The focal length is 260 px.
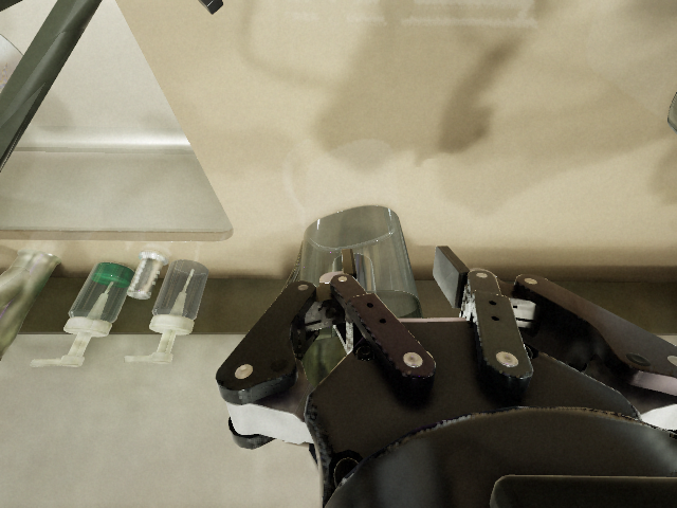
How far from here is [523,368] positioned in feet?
0.22

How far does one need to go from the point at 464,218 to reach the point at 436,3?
0.25m

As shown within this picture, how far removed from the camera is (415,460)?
0.125 feet

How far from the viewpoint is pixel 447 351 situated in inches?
3.29

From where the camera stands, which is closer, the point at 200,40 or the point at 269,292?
the point at 200,40

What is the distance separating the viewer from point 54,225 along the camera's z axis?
426 millimetres

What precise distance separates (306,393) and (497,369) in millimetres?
52

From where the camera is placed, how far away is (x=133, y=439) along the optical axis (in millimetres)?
398

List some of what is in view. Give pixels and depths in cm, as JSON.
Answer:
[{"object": "soap dispenser", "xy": [91, 311], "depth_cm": 41.6}]

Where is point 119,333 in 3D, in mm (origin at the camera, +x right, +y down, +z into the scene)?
(-394, 143, 474)

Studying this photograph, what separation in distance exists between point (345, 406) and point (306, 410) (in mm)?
11

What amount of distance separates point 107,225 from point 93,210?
4.9 centimetres

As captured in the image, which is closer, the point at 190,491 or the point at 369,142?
the point at 369,142

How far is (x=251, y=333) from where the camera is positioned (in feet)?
0.30

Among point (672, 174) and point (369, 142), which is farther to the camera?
point (672, 174)

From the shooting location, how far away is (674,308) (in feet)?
1.69

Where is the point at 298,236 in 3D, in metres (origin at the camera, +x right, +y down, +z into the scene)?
(-0.060, -0.026, 0.401)

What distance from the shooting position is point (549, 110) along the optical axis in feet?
0.78
